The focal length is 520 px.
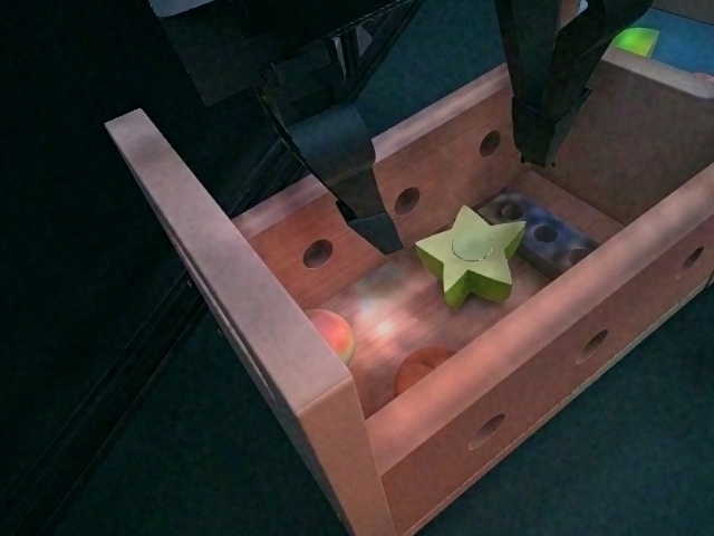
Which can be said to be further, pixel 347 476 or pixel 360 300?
pixel 360 300

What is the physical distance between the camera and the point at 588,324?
0.550 feet

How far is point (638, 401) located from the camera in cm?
21.5

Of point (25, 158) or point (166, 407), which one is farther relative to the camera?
point (166, 407)

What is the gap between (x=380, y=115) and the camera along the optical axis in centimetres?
37.7

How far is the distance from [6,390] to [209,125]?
161 millimetres

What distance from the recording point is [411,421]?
0.145m

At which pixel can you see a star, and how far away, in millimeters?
(480,248), 228 millimeters

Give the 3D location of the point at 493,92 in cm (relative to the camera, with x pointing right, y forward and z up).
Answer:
(6.3, 24.1, 8.2)

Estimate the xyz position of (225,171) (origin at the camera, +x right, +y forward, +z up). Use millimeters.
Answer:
(-79, 313, 58)

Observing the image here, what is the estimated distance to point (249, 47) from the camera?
0.123 meters

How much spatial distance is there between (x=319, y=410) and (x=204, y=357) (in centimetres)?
18.1

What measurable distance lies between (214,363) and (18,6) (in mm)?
166

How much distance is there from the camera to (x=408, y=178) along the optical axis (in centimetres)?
24.0

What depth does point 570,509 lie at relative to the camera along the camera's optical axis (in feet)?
0.632

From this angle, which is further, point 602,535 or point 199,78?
point 602,535

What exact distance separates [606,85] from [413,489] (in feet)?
0.614

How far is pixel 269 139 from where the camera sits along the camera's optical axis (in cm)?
35.2
